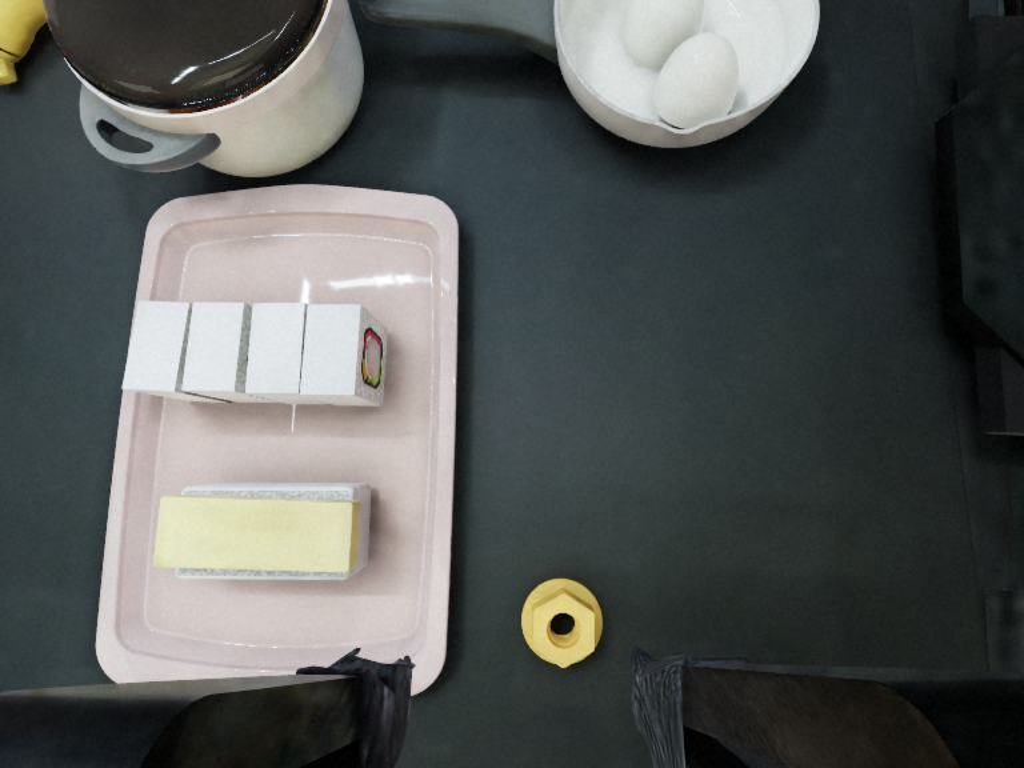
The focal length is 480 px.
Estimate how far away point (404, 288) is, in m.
0.230
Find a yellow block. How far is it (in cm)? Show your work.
Pixel: (274, 520)
Endpoints: (157, 530), (358, 536)
Size in pixels = sqrt((358 - 157)**2 + (536 - 530)**2) = 201 px
Real size ~ 7.7 cm
Depth = focal length * real size / size in pixels = 480 * 7.7 / 201 = 18.4 cm
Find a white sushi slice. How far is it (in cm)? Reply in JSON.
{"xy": [267, 322], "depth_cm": 19.1}
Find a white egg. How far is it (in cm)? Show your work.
Pixel: (690, 83)
Endpoints: (662, 68), (735, 93)
Size in pixels = sqrt((735 - 662)**2 + (93 - 68)**2) = 77 px
Real size ~ 3.5 cm
Depth = focal length * real size / size in pixels = 480 * 3.5 / 77 = 21.8 cm
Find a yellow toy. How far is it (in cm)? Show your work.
Pixel: (548, 604)
Endpoints: (525, 639), (598, 603)
Size in pixels = sqrt((598 - 525)**2 + (639 - 603)**2) = 81 px
Real size ~ 3.4 cm
Depth = focal length * real size / size in pixels = 480 * 3.4 / 81 = 20.1 cm
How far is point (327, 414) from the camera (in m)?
0.221
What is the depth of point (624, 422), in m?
0.219
